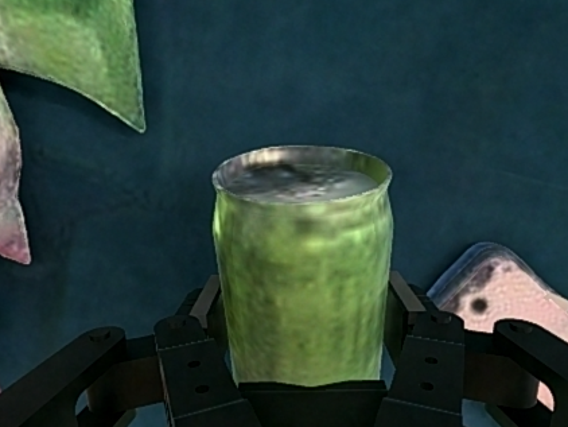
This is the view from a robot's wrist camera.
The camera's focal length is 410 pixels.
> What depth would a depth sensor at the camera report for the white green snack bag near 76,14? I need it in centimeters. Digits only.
17.9
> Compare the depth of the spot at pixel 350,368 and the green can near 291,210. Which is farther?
spot at pixel 350,368
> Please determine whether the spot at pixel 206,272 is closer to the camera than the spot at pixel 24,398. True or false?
False.
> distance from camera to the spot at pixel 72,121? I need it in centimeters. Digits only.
22.0
